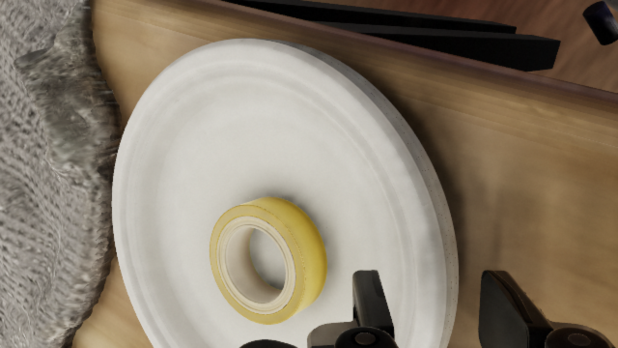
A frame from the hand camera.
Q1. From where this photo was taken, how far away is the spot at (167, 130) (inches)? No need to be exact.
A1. 9 in.

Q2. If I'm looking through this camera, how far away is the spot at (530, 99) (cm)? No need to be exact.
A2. 18 cm.

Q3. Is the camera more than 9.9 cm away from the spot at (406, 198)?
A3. Yes.

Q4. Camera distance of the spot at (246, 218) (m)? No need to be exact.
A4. 0.21 m.

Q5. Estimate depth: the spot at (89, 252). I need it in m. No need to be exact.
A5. 0.29 m.

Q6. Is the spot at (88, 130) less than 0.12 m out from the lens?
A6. No.

